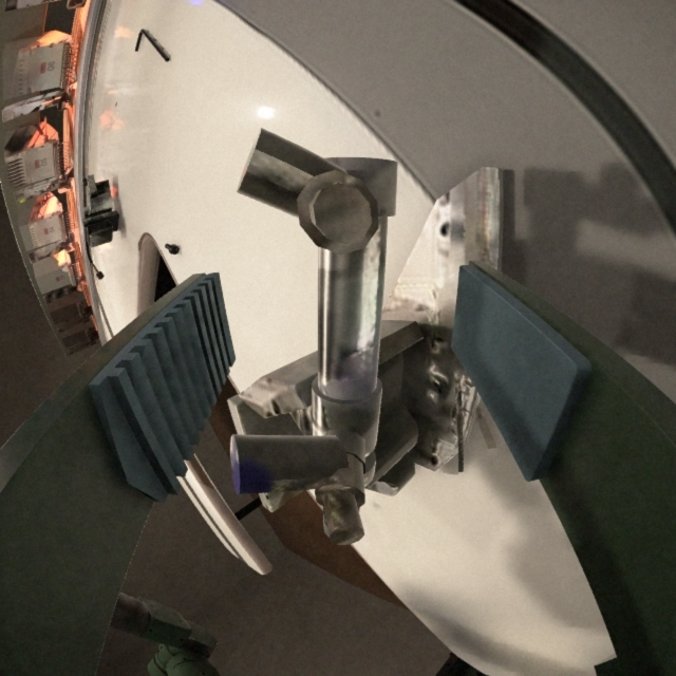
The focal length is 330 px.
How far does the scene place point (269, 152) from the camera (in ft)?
0.125

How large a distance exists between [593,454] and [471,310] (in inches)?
1.66

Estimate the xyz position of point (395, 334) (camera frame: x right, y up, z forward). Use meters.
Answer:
(0.020, 0.001, 0.112)

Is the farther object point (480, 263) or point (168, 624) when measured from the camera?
point (168, 624)

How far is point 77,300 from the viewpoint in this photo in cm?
127.5

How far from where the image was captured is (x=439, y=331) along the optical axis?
115 mm

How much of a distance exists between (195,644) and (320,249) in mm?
667

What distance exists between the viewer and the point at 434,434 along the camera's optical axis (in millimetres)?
134

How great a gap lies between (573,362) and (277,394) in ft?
0.248

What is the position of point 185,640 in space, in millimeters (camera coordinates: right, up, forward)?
(-257, -510, 344)

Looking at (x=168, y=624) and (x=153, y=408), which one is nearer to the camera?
(x=153, y=408)

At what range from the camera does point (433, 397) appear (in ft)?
0.420

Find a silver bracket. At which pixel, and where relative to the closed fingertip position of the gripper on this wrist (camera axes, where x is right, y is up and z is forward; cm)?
(395, 373), offset (2.0, -1.9, 3.6)

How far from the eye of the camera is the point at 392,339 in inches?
4.35

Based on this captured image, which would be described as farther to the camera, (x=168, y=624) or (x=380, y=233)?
(x=168, y=624)

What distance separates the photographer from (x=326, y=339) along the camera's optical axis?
7.1 centimetres

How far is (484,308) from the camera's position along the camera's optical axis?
0.061 m

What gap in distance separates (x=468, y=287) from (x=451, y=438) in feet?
0.269
